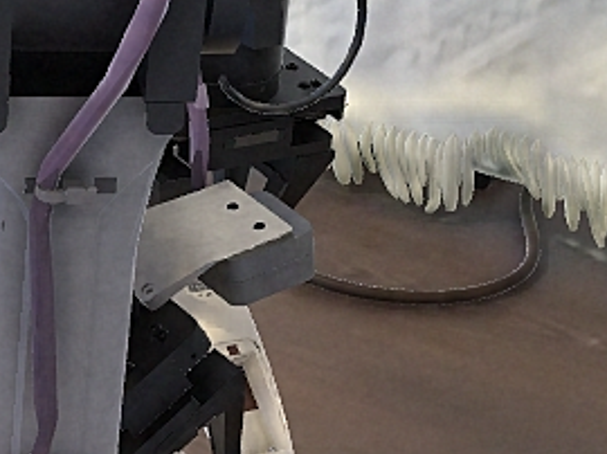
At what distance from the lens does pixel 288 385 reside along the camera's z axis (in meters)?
1.50

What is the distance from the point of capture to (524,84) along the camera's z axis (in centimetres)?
163.4

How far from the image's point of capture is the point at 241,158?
1308 mm

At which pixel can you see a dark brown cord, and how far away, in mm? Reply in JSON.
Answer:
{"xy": [390, 295], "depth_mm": 1581}

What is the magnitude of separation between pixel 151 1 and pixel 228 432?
0.42 metres

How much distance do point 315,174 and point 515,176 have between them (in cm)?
33.6

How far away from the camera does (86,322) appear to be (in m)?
0.90

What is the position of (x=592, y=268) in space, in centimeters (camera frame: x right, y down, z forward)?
(15.7, 2.3, 164.5)

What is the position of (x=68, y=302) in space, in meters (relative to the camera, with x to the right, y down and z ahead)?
(-0.069, 0.022, 0.893)

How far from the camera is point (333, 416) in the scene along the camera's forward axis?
4.827 ft

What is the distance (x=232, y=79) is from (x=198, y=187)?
7.1cm

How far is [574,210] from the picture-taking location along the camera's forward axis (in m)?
1.65

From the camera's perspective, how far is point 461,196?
1679mm

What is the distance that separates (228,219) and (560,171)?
17.85 inches

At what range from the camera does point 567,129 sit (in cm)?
163.0
